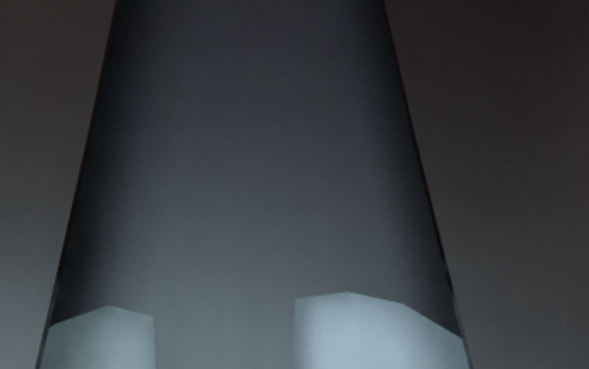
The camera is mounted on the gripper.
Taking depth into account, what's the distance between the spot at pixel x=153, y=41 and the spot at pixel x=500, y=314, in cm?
about 4.1cm
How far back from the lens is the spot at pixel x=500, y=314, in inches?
about 3.2in
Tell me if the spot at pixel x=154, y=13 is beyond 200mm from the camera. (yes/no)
no
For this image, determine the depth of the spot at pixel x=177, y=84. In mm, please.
about 95mm
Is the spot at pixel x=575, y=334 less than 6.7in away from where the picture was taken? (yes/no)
yes
